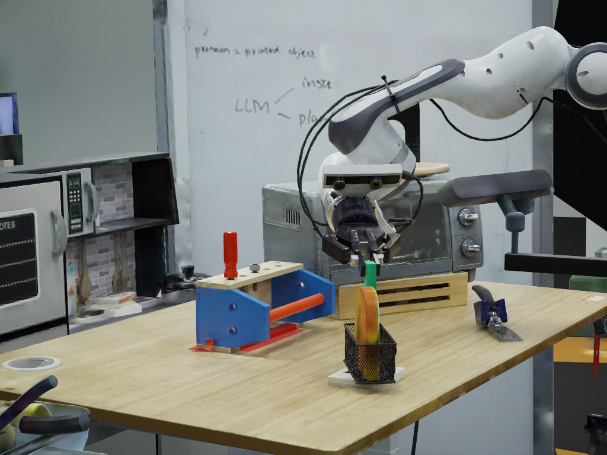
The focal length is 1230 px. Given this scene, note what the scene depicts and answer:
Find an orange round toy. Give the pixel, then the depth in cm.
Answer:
(364, 297), 184.3 cm

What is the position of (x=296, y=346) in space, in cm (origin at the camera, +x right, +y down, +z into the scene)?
(-1.2, 20.7, 213.0)

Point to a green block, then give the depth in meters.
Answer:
[371,276], 1.926 meters

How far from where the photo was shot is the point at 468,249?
96.55 inches

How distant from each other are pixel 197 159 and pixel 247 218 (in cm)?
22.2

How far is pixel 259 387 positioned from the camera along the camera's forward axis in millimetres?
1867

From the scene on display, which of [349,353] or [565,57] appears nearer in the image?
[349,353]

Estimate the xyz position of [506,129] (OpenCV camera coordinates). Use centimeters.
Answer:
(53.3, -25.8, 322.5)

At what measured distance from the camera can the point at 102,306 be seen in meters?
2.957

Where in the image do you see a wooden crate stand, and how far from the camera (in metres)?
(449, 294), 2.456 metres

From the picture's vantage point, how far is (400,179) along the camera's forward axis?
2050 millimetres

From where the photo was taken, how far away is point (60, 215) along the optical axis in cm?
245.1

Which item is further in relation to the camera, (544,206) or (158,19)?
(158,19)

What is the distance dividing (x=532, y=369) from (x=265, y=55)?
111.7cm

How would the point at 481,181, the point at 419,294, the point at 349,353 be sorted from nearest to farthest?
1. the point at 481,181
2. the point at 349,353
3. the point at 419,294

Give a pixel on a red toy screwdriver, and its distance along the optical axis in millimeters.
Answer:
[230, 274], 2100 millimeters

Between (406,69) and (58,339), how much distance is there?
1432mm

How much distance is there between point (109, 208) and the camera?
120.46 inches

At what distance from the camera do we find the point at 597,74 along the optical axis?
6.408ft

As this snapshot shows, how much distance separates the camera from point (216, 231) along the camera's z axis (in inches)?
136.83

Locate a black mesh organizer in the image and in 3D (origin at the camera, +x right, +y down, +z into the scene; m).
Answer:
(351, 363), at (0.074, 0.210, 1.892)

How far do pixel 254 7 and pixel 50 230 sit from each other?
1.153m
